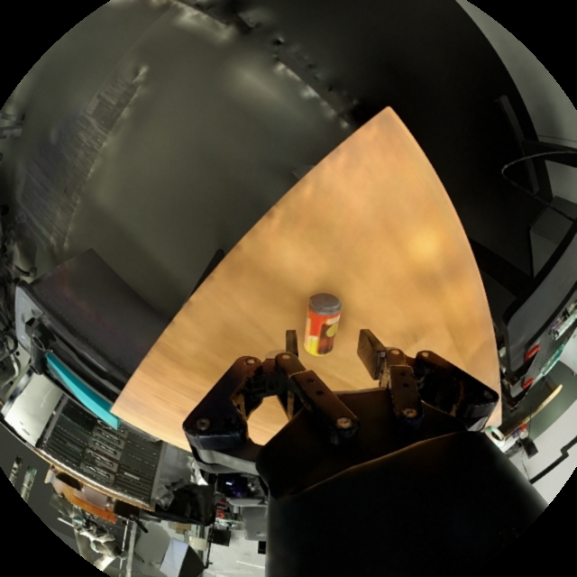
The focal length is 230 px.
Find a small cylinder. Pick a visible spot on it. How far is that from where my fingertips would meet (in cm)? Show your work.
Where the fingertips would meet: pixel (326, 340), depth ≈ 17.0 cm
Small cylinder: pixel (315, 335), depth ≈ 18.7 cm
Forward = object depth - fingertip depth = 18.7 - 17.0 = 1.7 cm
Right of the fingertips ≈ -0.7 cm
Down from the fingertips ≈ 0.0 cm
Distance = √(forward² + right² + down²) = √(1.7² + (-0.7)² + 0.0²) = 1.8 cm
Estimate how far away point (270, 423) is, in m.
0.31
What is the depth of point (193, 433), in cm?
6.4
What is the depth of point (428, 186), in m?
0.15
